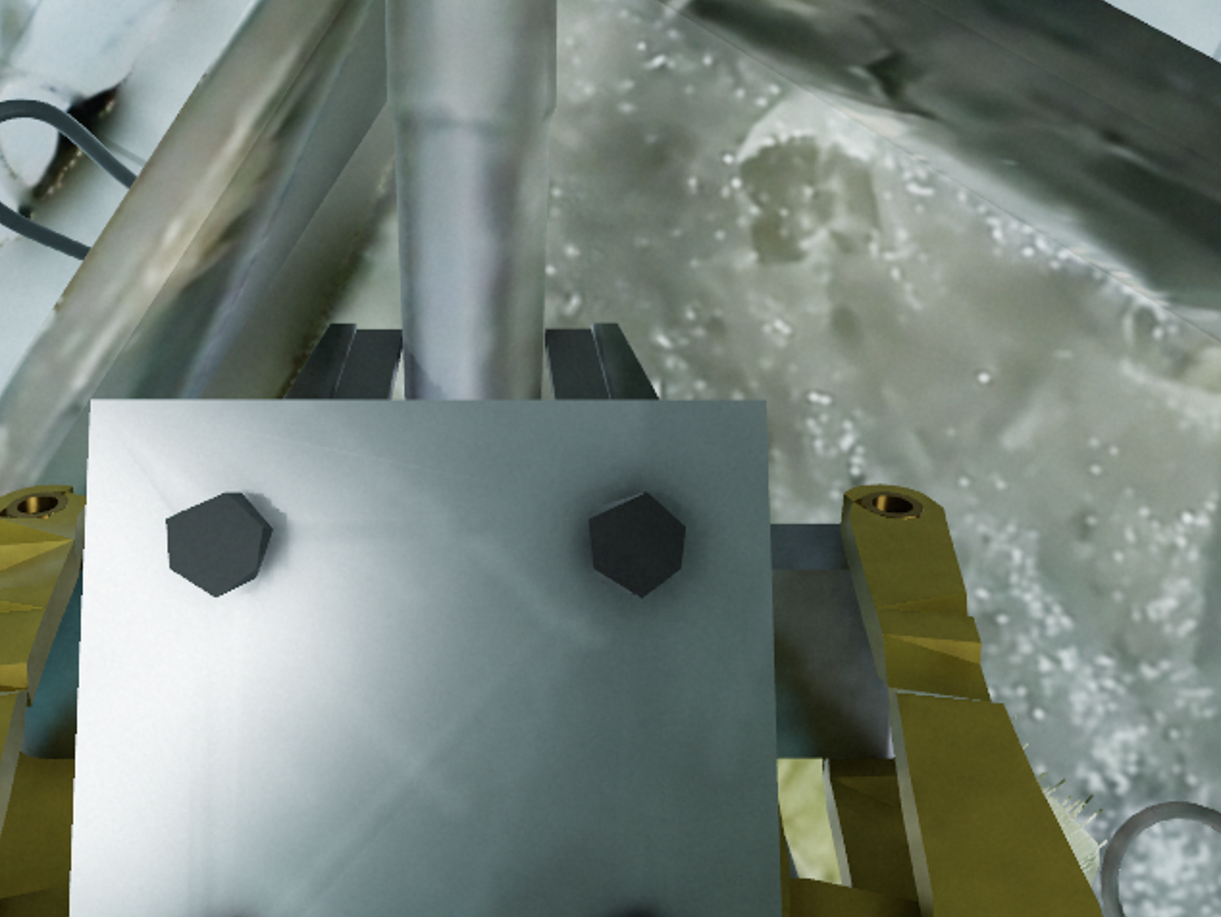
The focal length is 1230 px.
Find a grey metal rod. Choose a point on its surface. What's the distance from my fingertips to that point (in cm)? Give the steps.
Where the fingertips would meet: pixel (474, 388), depth ≈ 20.2 cm
Grey metal rod: pixel (455, 137), depth ≈ 18.3 cm
Ahead = object depth - fingertip depth = 18.3 - 20.2 = -1.9 cm
Right of the fingertips ≈ -0.3 cm
Down from the fingertips ≈ -3.9 cm
Straight-line distance = √(ahead² + right² + down²) = √((-1.9)² + (-0.3)² + (-3.9)²) = 4.3 cm
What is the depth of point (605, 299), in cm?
27.3
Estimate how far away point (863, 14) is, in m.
0.23
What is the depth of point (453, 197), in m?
0.18
